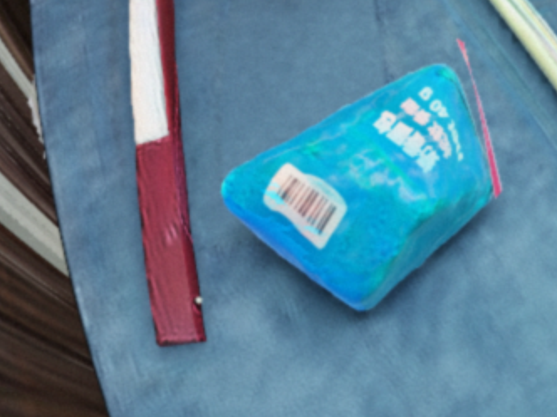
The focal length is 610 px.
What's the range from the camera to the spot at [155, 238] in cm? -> ~37.2 cm
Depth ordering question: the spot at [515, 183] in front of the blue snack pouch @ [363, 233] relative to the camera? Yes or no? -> no
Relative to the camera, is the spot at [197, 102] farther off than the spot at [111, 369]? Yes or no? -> yes
